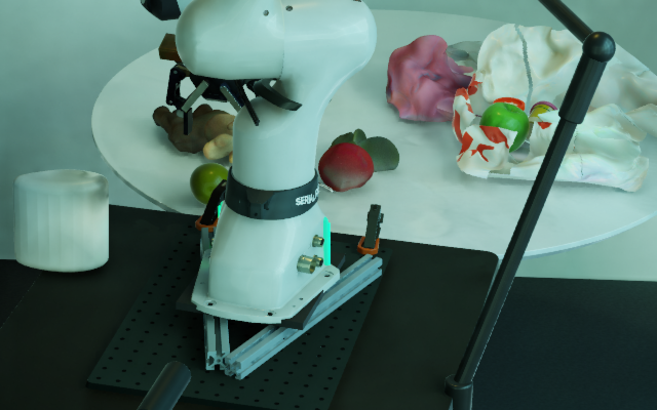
Quick one: is the white rounded block under 0.09 metres wide?

No.

